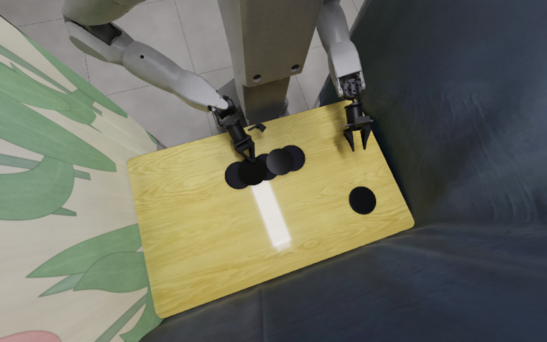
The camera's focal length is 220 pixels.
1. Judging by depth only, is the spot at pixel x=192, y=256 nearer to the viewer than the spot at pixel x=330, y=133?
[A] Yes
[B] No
[A]
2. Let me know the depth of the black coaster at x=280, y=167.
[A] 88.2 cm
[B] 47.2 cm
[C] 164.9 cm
[A]
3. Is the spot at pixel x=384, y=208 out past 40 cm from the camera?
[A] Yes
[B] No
[A]
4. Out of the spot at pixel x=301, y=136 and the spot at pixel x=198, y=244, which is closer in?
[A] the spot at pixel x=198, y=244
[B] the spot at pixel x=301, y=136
[A]
